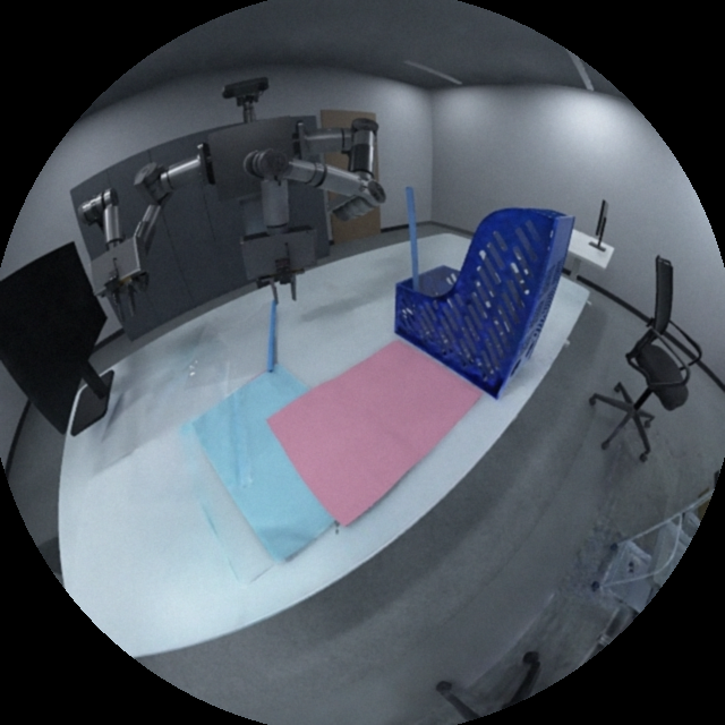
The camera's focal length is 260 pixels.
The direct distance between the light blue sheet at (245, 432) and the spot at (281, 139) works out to 85 centimeters.
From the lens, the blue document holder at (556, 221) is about 21 centimeters away.
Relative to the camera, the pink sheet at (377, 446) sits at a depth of 36 centimeters.
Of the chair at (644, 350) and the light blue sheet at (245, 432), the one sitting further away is the chair.
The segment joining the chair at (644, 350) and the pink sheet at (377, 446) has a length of 157 centimeters.
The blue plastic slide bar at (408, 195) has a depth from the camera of 35 centimeters.
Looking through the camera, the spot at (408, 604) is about 64 centimeters away.
